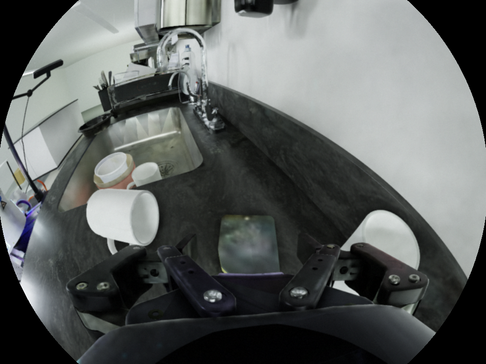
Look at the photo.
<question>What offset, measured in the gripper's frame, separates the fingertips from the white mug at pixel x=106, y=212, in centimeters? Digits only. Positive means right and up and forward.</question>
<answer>[-16.3, 1.7, 0.9]</answer>
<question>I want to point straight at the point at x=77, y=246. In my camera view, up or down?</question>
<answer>down</answer>
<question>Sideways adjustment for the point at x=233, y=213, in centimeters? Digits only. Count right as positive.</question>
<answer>-1.7</answer>
